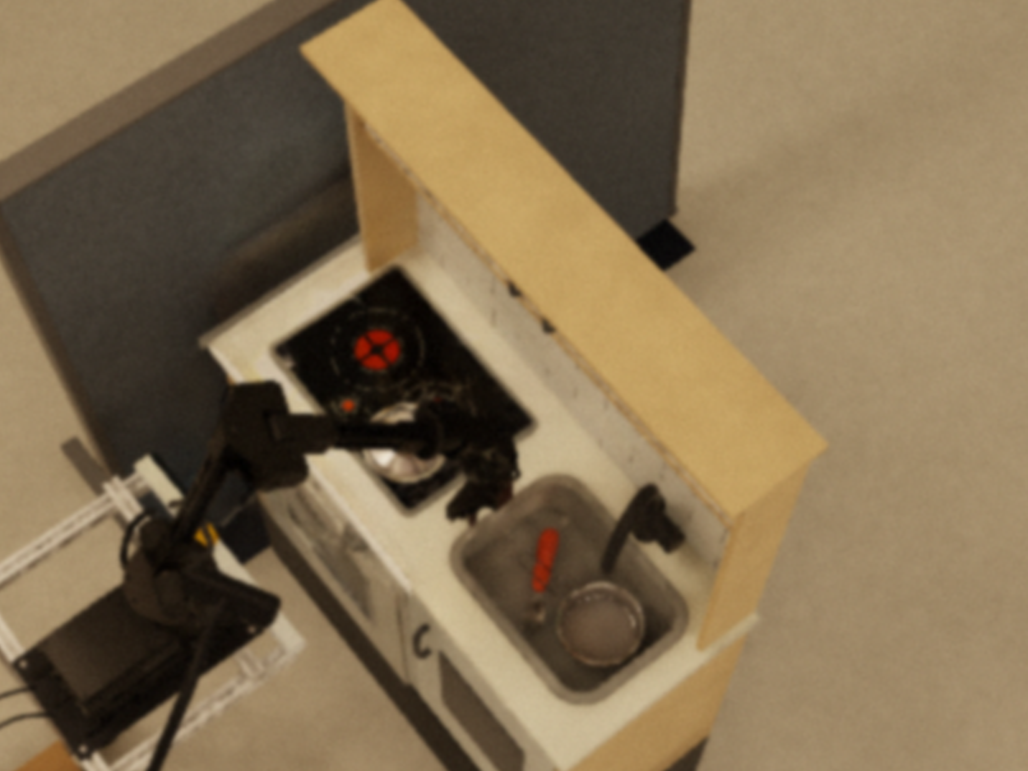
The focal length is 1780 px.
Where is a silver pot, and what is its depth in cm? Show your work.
Location: (582, 626)
Endpoints: (556, 621), (621, 587)
Size in the image = sqrt((621 - 556)^2 + (621 - 587)^2) = 73 px
True size: about 8.5 cm
Distance from the camera = focal length * true size / size in the image = 1780 * 8.5 / 73 = 207.3 cm
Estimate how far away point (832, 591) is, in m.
2.71
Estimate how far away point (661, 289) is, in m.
1.64
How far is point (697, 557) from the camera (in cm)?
199.2
